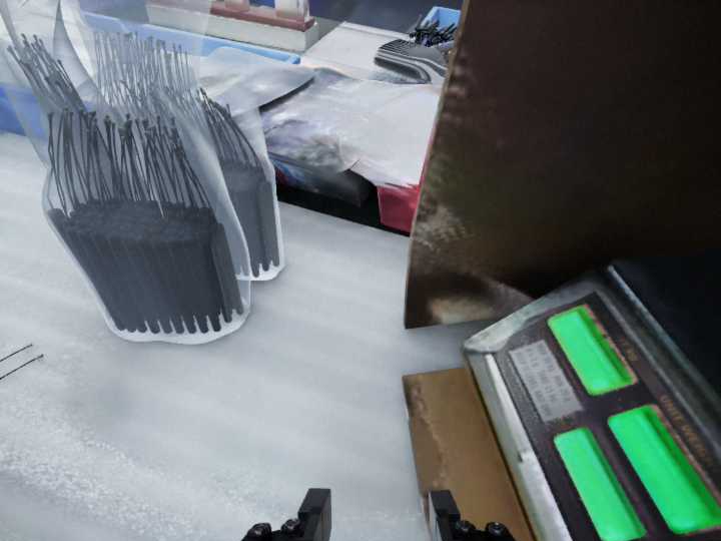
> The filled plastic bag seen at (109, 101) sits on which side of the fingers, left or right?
Left
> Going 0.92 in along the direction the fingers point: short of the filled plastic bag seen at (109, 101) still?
Yes
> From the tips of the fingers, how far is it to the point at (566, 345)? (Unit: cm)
Approx. 19.8 cm
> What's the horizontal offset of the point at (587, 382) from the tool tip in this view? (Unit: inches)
5.7 in right
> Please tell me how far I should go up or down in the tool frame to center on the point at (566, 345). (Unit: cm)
5.2 cm up
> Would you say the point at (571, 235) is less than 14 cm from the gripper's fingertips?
No
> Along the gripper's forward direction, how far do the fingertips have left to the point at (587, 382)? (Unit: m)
Approx. 0.113 m
